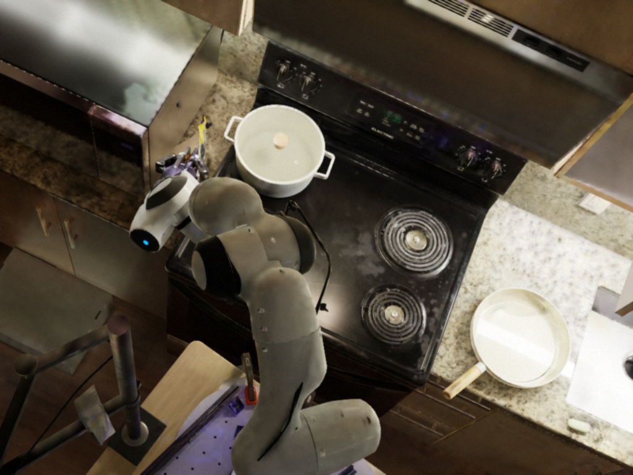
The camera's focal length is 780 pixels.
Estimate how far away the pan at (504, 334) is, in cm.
223.4
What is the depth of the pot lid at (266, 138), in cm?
211.7
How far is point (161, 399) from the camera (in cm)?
168.0
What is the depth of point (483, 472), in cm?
291.2
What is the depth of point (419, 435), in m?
2.761
